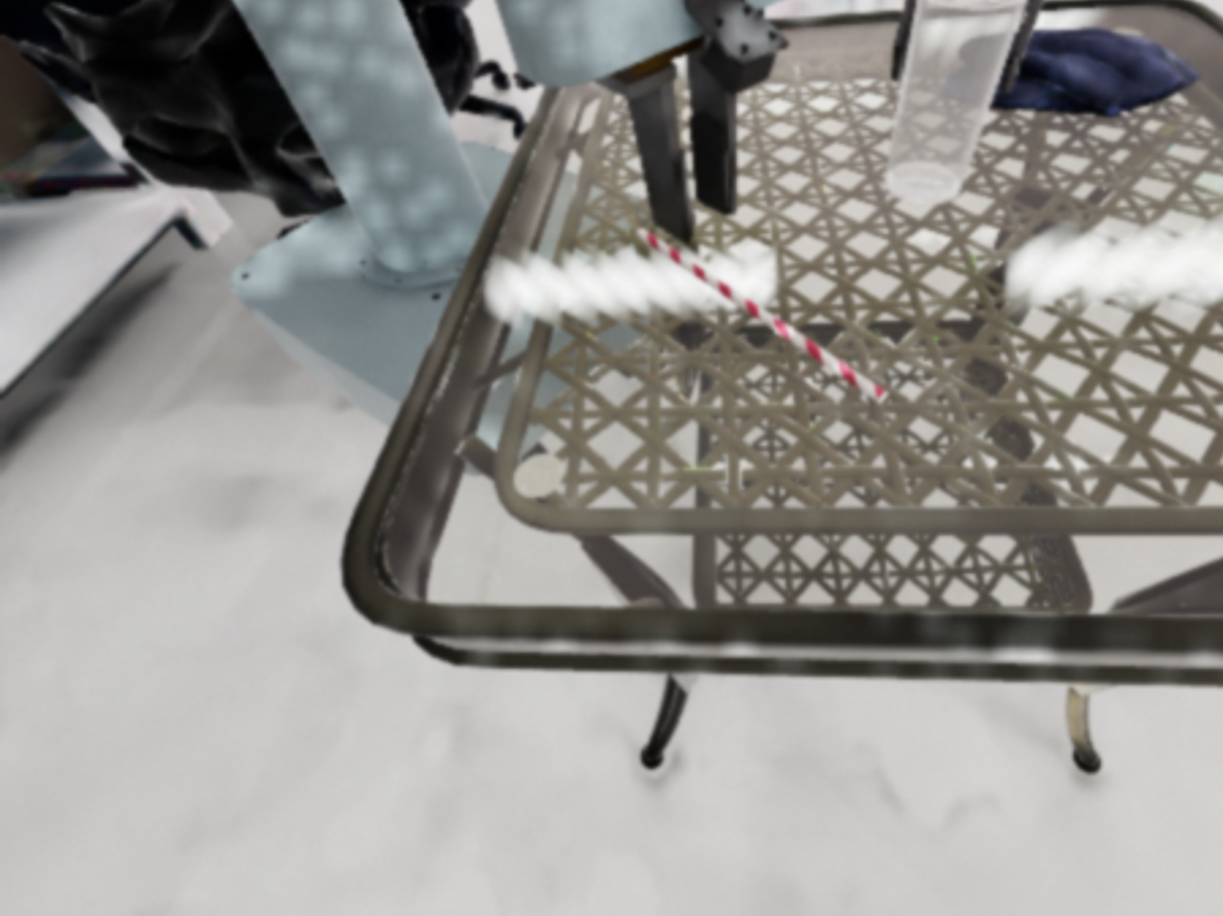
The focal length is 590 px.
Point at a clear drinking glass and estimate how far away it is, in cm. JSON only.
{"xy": [952, 91], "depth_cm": 34.7}
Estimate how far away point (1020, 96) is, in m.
0.47
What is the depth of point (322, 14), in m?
0.63
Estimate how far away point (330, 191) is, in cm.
96.6
